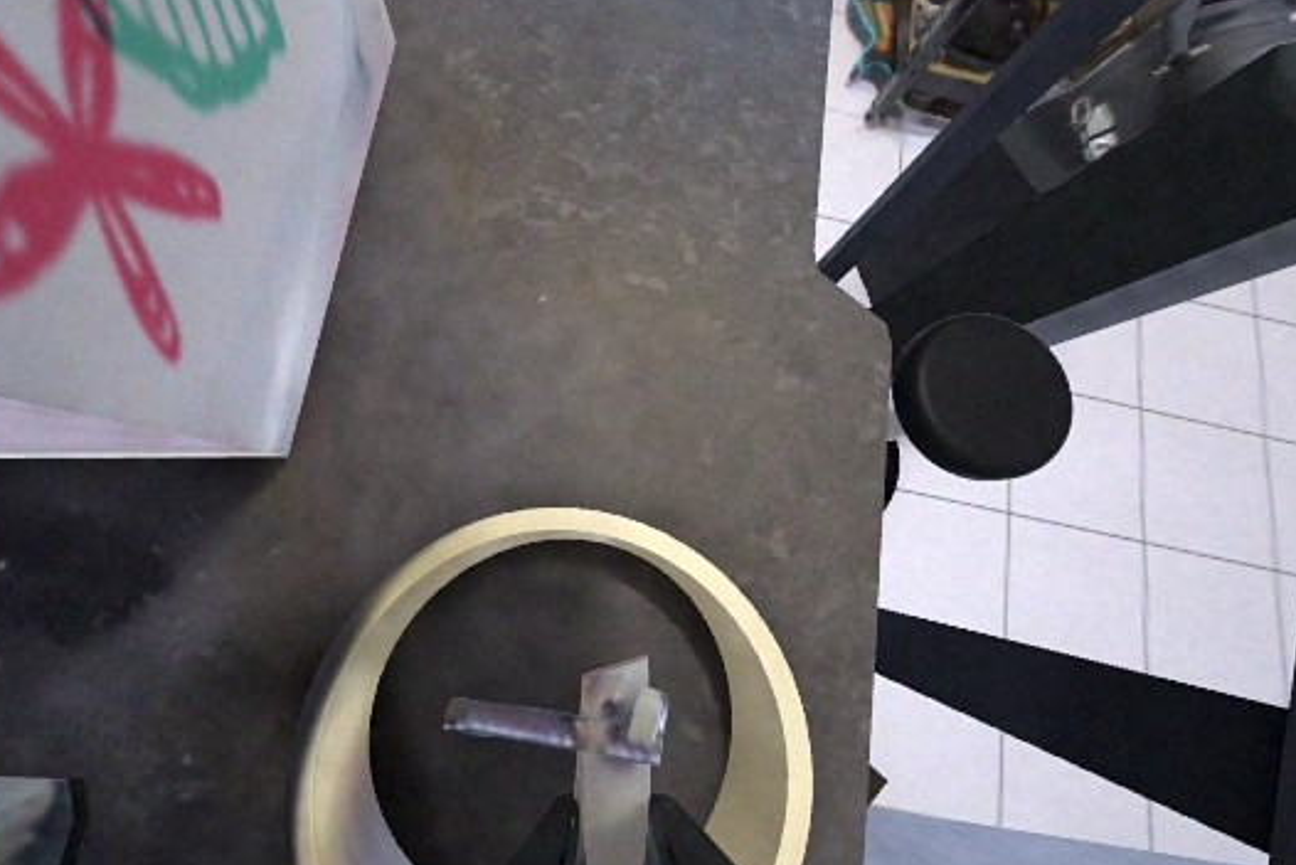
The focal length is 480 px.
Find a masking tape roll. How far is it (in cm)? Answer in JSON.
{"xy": [769, 797], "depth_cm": 9.5}
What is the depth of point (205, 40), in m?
0.078
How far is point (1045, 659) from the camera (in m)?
0.217
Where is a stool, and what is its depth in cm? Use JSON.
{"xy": [981, 395], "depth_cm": 56.3}
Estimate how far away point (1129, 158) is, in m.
0.498
